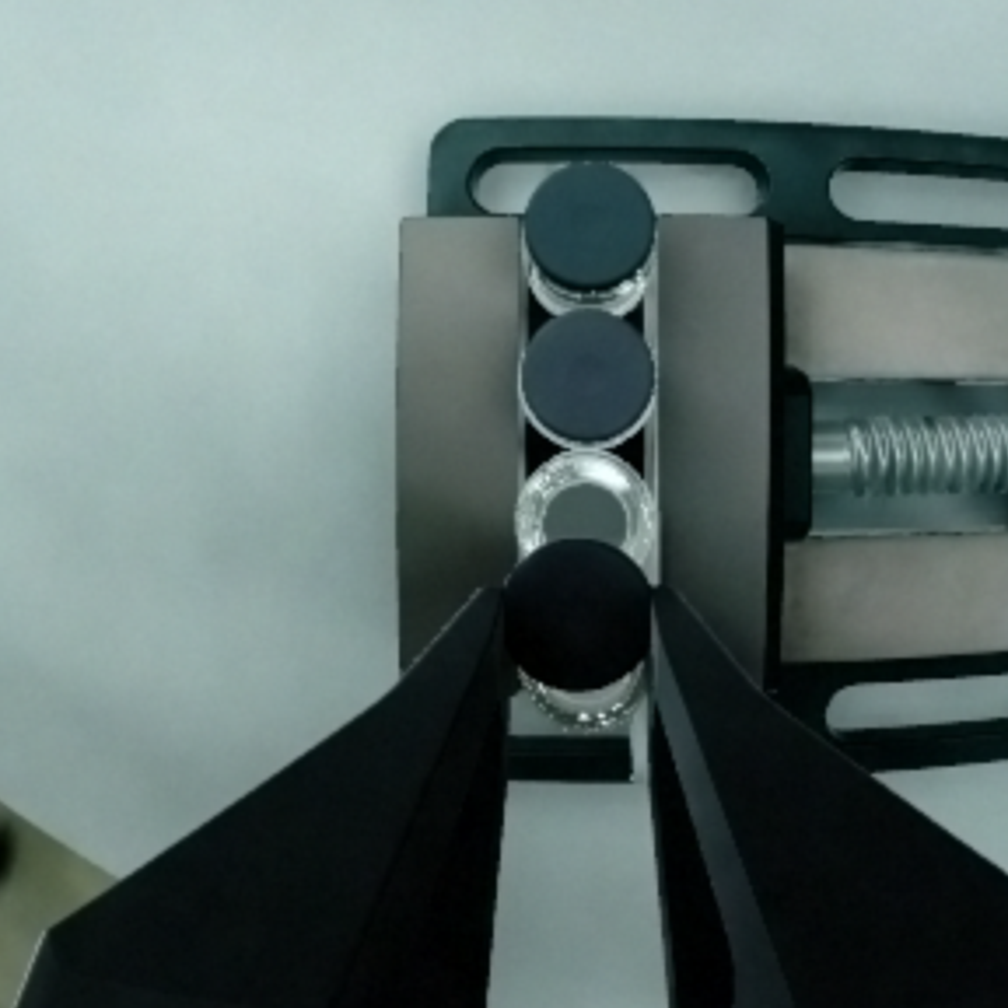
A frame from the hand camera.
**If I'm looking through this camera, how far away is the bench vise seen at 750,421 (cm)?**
about 14.5 centimeters

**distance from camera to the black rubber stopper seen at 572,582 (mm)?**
about 109 millimeters

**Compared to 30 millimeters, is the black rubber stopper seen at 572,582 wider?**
no

